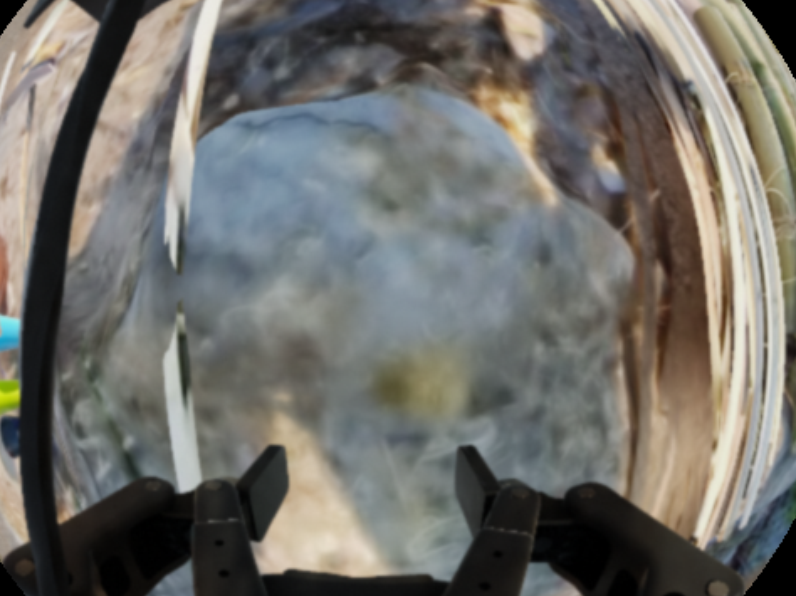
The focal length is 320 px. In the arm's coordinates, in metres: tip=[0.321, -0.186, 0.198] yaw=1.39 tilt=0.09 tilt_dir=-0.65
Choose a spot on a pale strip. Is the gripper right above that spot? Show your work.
Pale strip: at (182, 173)
Spot straight below the gripper: (382, 386)
Error right in the picture ≈ -0.163 m
Error up in the picture ≈ 0.165 m
Picture right, in the arm's axes = (cos(yaw), sin(yaw)) = (cos(1.39), sin(1.39)) = (0.180, 0.984)
Picture up, in the arm's axes = (-sin(yaw), cos(yaw)) = (-0.984, 0.180)
Move = error right × picture right + error up × picture up = -0.163 × (0.180, 0.984) + 0.165 × (-0.984, 0.180) = (-0.192, -0.131) m
Target = tip + move = (0.321, -0.186) + (-0.192, -0.131) = (0.129, -0.317) m
Distance to move = √((-0.192)² + (-0.131)²) = 0.232 m
Lined up (within 0.02 m)? 0.232 ≥ 0.02, so no
